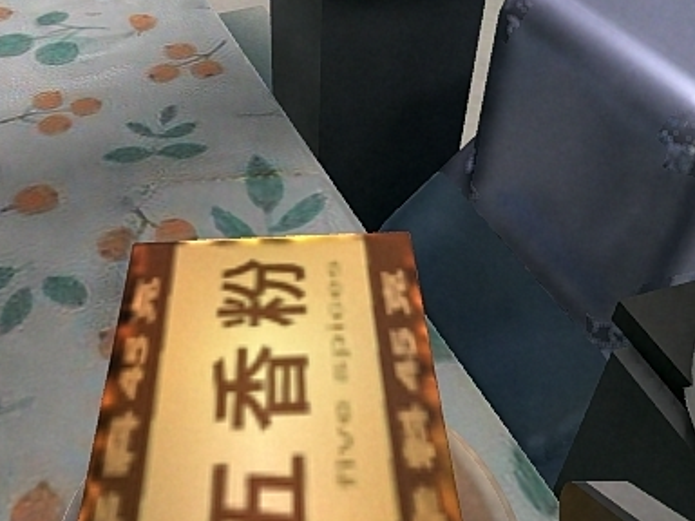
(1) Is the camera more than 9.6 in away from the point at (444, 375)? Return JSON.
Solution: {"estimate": true}
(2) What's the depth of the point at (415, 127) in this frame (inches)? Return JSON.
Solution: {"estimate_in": 27.8}
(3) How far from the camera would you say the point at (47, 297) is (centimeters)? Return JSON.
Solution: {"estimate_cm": 34.6}
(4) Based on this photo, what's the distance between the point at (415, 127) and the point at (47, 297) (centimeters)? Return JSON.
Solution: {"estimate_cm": 43.1}
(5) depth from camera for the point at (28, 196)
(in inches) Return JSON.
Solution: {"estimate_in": 15.6}
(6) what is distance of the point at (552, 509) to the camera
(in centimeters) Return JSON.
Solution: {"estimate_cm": 28.7}
